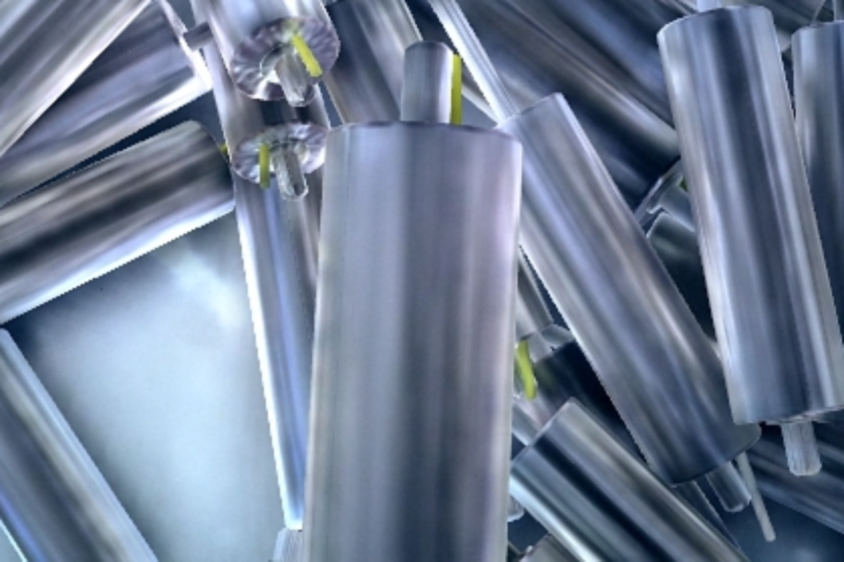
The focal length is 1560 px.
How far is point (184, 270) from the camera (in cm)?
22.9
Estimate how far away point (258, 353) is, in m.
0.22
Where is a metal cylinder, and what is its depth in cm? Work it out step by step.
Position in the image: (444, 188)
Edges: (316, 299), (515, 307)
Size in pixels = √((515 − 316)² + (307 − 299)²) = 199 px
Actual size ≈ 1.4 cm
Distance = focal length × actual size / size in pixels = 1560 × 1.4 / 199 = 11.0 cm
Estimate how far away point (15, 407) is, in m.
0.21
